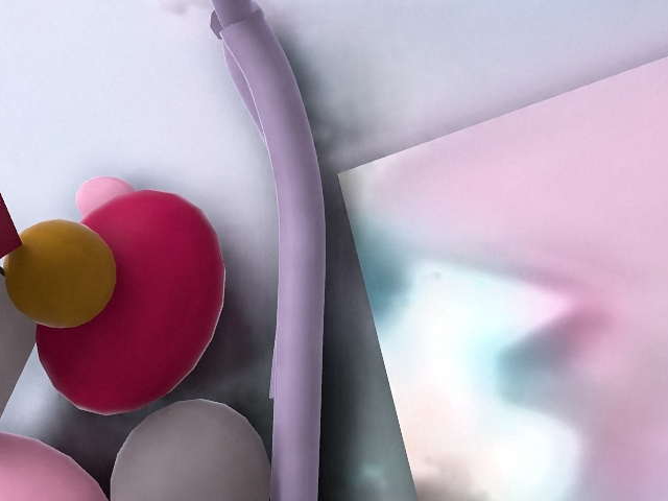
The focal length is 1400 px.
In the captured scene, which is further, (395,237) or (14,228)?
(395,237)

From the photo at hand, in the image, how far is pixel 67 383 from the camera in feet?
0.947

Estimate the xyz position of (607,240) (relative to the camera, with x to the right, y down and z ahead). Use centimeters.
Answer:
(5.5, -0.2, 28.1)

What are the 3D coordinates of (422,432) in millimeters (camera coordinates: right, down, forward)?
(18, 37, 282)

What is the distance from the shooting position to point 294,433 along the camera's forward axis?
0.282m

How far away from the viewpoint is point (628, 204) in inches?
11.10

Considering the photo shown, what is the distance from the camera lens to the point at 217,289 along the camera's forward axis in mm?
290

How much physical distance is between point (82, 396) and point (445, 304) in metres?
0.077

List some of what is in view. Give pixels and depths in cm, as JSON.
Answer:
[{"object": "lavender curved toy", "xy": [291, 375], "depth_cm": 28.3}, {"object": "crimson toy", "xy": [146, 304], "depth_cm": 28.3}]

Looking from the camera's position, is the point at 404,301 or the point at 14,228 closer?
the point at 14,228

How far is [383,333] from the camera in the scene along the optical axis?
0.289 meters

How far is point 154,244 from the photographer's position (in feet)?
0.938

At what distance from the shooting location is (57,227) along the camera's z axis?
0.275 metres

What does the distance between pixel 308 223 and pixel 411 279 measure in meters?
0.024

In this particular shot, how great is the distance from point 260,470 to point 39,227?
0.214ft

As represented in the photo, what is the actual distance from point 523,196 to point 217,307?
67mm

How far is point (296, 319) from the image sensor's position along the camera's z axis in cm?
28.5
